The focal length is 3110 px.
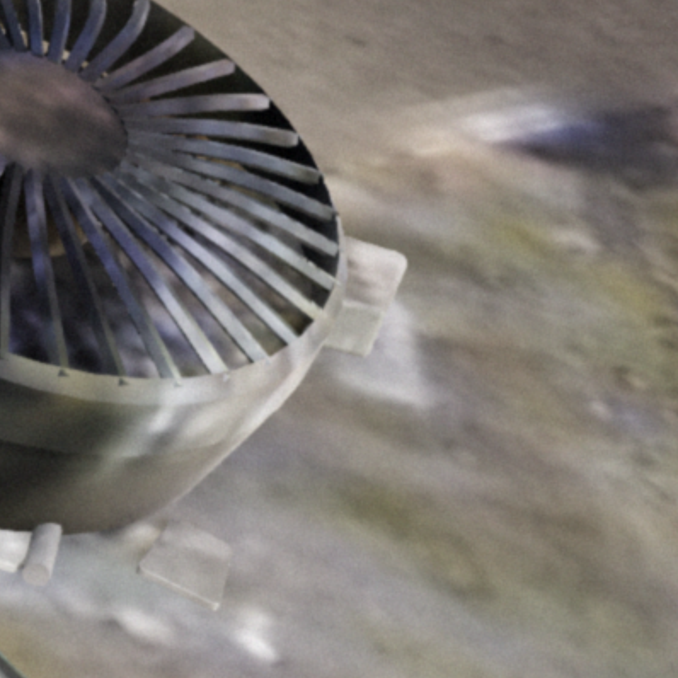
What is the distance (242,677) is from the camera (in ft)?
2.79

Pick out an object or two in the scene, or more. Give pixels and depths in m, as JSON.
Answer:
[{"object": "fan", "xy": [22, 304], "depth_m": 0.862}]

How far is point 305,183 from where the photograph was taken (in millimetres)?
941

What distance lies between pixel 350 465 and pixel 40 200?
153 millimetres

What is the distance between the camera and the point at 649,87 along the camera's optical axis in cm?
125.7

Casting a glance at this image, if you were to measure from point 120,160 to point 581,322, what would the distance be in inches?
9.68

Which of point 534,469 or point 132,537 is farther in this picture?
point 534,469

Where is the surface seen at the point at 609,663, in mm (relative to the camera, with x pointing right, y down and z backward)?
(80, 96, -916)

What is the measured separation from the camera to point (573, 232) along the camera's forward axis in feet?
3.71

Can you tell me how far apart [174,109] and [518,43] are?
35.6 centimetres

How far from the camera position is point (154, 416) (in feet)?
2.74

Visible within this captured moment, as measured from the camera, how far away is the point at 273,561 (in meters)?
0.90

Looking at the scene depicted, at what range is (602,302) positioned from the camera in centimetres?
109.6

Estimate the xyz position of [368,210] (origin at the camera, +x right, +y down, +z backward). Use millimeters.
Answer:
(10, -45, -1092)

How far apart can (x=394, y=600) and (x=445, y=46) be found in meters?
0.37

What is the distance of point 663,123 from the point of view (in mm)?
1233

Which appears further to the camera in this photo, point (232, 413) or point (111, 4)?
point (111, 4)
